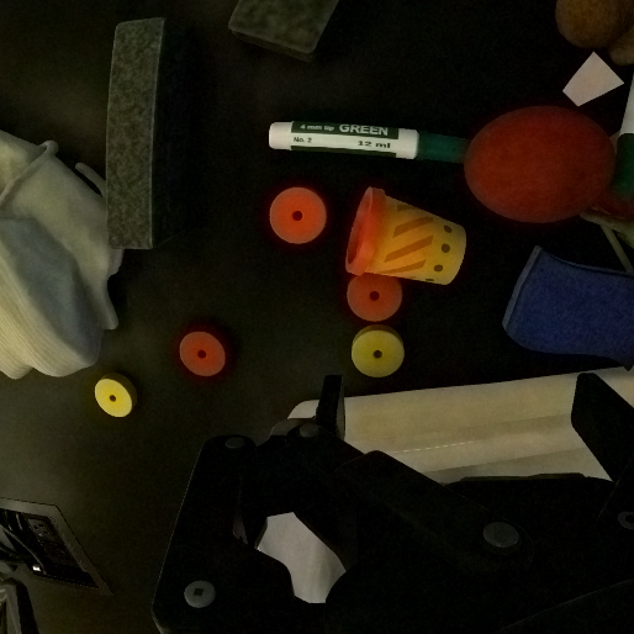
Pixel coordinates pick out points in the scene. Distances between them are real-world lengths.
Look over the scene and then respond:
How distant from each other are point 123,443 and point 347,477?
0.335m

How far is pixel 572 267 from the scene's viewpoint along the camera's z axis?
0.250m

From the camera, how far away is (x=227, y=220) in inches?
11.24

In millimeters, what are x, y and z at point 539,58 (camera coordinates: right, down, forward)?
(128, -164, 225)

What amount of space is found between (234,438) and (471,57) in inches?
9.79

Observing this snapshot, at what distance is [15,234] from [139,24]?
142mm

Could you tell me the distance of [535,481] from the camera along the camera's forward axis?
0.086 m

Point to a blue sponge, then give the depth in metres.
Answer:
(549, 311), 0.262 metres

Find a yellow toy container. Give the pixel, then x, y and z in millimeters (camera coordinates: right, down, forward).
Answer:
(397, 253), at (42, -34, 237)

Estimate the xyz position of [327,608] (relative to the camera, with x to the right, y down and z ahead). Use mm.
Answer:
(0, 47, 64)

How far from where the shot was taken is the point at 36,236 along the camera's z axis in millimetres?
252

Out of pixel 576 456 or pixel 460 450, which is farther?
pixel 576 456

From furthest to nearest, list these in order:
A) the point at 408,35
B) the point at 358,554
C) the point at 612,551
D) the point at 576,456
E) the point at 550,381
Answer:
the point at 576,456, the point at 550,381, the point at 408,35, the point at 358,554, the point at 612,551

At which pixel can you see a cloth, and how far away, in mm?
(15, 276), 237 mm

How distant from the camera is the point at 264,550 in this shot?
0.823 feet

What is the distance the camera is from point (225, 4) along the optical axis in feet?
0.771

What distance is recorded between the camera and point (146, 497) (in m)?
0.386

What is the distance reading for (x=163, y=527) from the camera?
1.309ft

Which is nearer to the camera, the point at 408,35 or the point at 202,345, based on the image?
the point at 408,35

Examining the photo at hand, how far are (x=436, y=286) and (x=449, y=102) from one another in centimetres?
11.8
